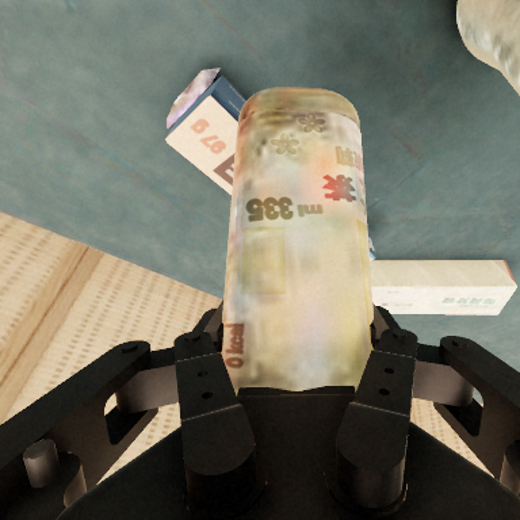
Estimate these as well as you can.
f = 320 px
**Question:** how far the white toothpaste box seen at (486, 282) from gripper fingers
(1) 17.8 cm (2) 48.5 cm (3) 29.4 cm (4) 80.1 cm
**Answer:** 3

